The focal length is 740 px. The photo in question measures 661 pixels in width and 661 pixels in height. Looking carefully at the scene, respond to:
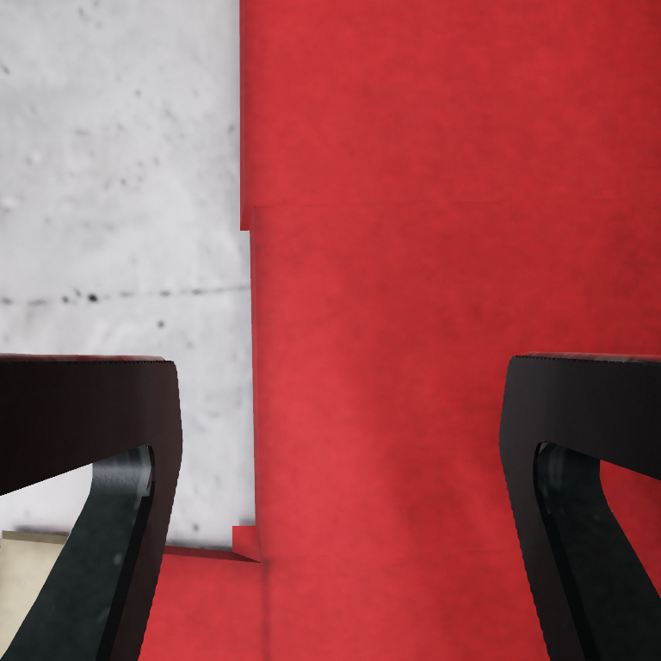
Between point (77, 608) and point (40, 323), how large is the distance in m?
0.096

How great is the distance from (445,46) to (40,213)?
0.091 m

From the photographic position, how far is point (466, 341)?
0.484ft

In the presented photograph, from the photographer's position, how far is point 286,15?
15.4 cm

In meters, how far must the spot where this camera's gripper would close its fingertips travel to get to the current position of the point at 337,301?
0.061

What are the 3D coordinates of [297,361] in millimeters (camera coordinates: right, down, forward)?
(-7, 6, 147)

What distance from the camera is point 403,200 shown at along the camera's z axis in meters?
0.150

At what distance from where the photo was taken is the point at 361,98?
15.2 cm

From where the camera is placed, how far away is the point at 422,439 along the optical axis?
145 mm

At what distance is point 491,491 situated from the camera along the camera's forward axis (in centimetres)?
14.5

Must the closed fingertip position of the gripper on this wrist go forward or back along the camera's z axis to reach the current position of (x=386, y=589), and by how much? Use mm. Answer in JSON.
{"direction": "forward", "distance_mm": 53}

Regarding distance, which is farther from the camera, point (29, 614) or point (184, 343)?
point (184, 343)

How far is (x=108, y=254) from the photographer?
0.504ft

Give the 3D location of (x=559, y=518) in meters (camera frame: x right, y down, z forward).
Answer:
(0.023, 0.019, 0.073)

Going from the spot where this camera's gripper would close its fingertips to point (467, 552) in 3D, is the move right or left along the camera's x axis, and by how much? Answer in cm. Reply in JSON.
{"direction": "right", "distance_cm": 2.5}

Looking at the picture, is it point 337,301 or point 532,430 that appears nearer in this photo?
point 532,430

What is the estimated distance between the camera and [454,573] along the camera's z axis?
0.143m

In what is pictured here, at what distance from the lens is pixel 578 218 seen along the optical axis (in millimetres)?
150

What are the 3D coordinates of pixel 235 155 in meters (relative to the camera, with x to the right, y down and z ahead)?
(-0.020, -0.037, 0.156)

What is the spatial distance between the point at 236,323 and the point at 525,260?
6.0 centimetres

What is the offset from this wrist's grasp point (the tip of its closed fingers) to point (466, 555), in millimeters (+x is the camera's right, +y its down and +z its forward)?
(25, 34, 54)

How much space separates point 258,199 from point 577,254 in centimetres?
6.5

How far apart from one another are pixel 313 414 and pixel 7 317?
0.216ft

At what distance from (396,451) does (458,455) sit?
0.040 ft

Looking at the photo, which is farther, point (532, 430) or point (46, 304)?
point (46, 304)
